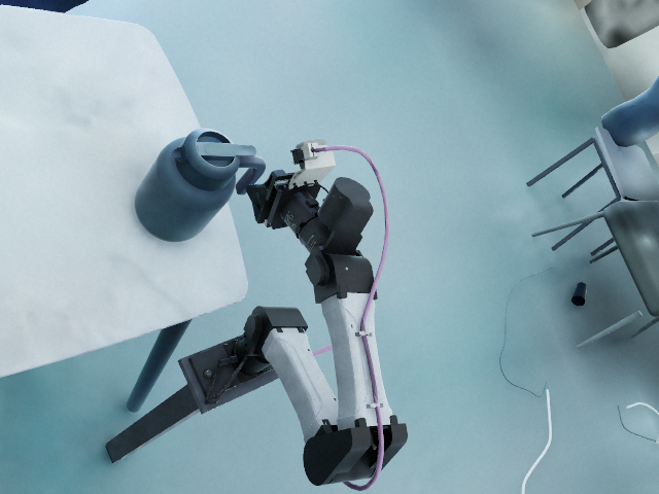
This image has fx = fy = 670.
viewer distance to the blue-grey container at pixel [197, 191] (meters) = 1.09
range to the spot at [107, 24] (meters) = 1.36
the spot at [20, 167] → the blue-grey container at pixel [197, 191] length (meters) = 0.31
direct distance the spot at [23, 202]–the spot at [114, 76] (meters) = 0.34
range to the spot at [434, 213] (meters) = 2.85
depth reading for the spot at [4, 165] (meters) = 1.11
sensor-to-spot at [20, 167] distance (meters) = 1.13
